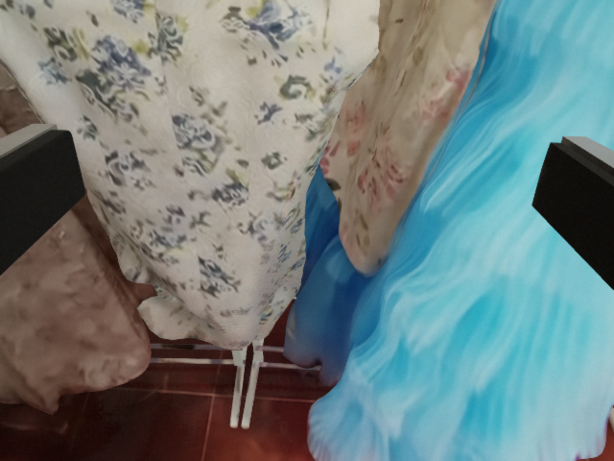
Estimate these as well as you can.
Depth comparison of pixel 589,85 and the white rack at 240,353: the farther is the white rack at 240,353.
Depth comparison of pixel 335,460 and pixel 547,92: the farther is pixel 335,460.
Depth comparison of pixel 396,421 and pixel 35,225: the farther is pixel 396,421.
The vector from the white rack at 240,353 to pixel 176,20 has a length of 1.171 m.
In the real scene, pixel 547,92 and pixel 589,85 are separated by 0.030 m, point to point.
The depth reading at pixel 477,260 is 0.437 m.
